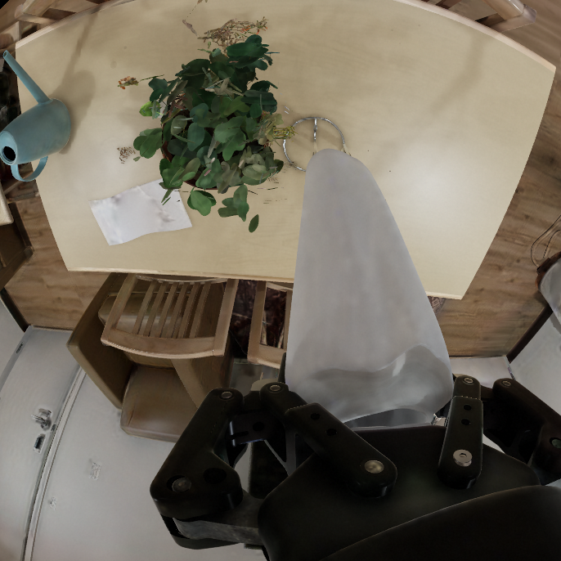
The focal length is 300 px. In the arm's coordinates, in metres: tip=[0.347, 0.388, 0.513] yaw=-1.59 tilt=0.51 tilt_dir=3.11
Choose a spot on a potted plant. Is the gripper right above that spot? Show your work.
Potted plant: at (218, 101)
Going straight down, the gripper lands at: (320, 141)
Offset right in the picture ≈ -0.163 m
Offset up in the picture ≈ 0.108 m
Picture right, in the arm's axes = (cos(yaw), sin(yaw)) = (cos(-1.59), sin(-1.59)) = (-0.019, -1.000)
Picture up, in the arm's axes = (-sin(yaw), cos(yaw)) = (1.000, -0.019)
Move = offset right × picture right + offset up × picture up = -0.163 × (-0.019, -1.000) + 0.108 × (1.000, -0.019) = (0.111, 0.161) m
New position = tip + move = (0.347, 0.388) + (0.111, 0.161) = (0.458, 0.549) m
Length of the move = √(0.111² + 0.161²) = 0.196 m
Lined up (within 0.02 m)? 0.196 ≥ 0.02, so no
